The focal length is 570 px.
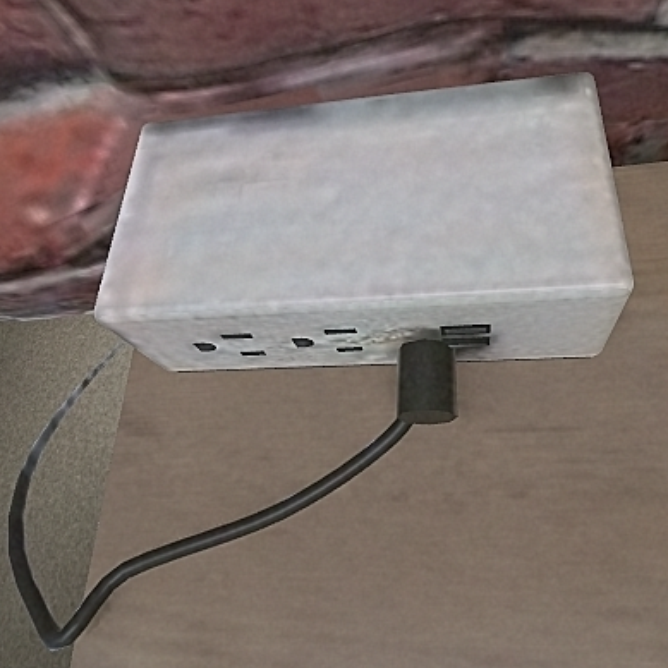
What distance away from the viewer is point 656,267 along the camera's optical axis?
17.4 cm

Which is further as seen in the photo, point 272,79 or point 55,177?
point 55,177

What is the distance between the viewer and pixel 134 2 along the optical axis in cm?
15.8

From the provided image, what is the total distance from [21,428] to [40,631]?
1224 mm

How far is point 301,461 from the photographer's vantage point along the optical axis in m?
0.177

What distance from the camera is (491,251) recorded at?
0.451ft

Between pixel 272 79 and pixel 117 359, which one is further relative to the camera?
pixel 117 359

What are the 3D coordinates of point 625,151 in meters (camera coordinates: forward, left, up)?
(0.217, -0.116, 0.072)

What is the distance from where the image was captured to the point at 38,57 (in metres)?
0.188

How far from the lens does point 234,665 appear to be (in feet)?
0.525

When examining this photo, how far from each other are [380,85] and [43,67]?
0.367ft

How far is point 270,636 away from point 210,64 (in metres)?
0.171

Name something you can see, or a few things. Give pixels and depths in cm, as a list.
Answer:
- white power strip box [325, 198]: 15.6 cm

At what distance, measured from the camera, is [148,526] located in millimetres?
181

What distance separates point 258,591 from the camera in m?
0.166

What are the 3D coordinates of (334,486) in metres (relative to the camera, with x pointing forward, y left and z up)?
(0.167, -0.001, -0.044)

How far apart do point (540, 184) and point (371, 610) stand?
123 mm

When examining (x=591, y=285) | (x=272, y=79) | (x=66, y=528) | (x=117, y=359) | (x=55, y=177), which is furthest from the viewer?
(x=117, y=359)
